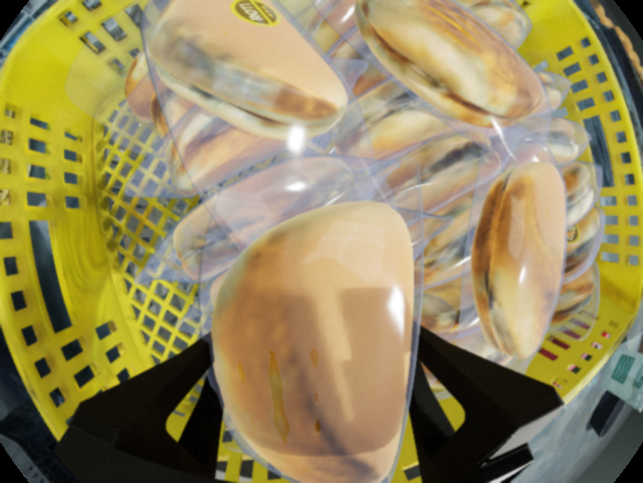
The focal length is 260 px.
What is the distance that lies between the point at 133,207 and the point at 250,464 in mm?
402

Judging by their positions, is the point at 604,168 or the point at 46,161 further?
the point at 604,168

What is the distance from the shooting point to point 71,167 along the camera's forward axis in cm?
16.5

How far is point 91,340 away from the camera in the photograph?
157 mm

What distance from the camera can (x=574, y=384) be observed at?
0.408ft

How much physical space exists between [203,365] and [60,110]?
28.3 cm

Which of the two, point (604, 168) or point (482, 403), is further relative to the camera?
point (604, 168)

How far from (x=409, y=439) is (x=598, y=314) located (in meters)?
0.279

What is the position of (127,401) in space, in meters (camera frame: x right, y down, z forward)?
(-0.049, 0.040, 0.044)

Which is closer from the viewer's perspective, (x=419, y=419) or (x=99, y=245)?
(x=419, y=419)

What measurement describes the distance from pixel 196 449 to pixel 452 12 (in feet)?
0.834

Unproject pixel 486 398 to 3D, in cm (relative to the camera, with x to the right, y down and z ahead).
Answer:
(3.9, 3.7, 4.5)

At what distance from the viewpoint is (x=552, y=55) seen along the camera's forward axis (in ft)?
0.614

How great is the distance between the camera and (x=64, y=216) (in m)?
0.154

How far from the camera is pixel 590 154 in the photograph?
0.652 ft

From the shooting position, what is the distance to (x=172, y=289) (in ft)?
0.724

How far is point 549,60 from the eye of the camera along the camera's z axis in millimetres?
196
